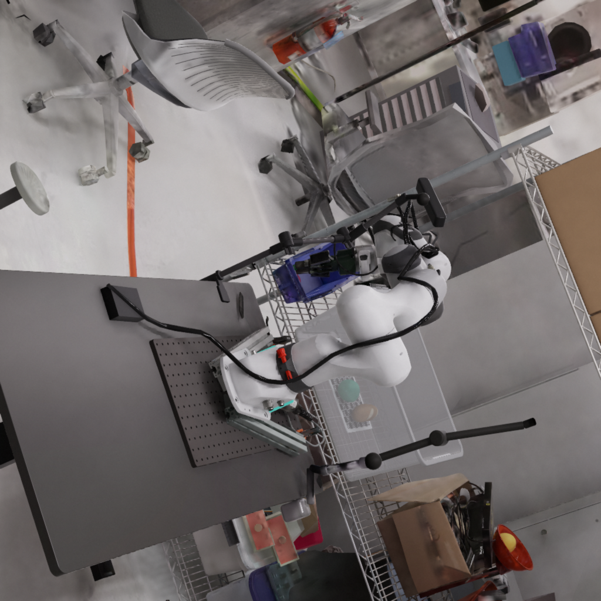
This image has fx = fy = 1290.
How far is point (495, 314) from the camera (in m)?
4.65
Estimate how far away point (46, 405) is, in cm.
248.1
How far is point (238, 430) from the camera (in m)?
3.12
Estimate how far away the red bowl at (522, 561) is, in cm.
363.3
